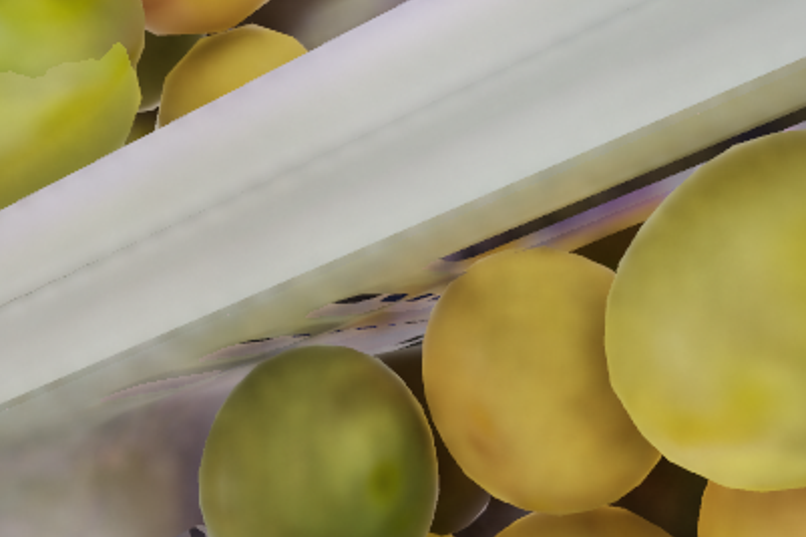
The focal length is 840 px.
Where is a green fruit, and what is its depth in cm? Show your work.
Position in the image: (340, 475)
Opposite edges: (198, 475), (438, 475)
Span in pixels = 438 - 198 = 240 px
Real span ≈ 5.3 cm
Distance from the camera = focal length · real span / span in pixels = 840 · 5.3 / 240 = 18.6 cm
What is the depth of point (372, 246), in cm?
11.0
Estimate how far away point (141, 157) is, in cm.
12.0
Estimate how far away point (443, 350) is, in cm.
17.3
